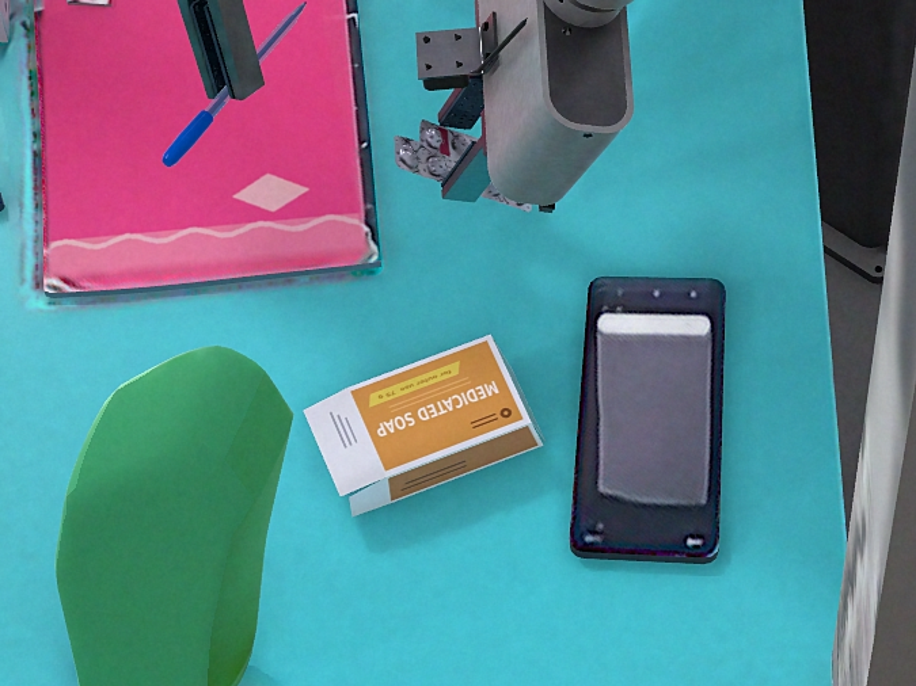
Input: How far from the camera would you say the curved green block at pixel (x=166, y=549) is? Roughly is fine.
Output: Relative to the camera, the curved green block at pixel (x=166, y=549) sits at a depth of 1.8 m.
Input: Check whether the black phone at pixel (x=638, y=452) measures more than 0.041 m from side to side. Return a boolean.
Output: true
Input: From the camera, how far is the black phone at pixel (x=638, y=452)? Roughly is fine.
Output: Along the camera's viewing axis, the black phone at pixel (x=638, y=452) is 1.9 m out.
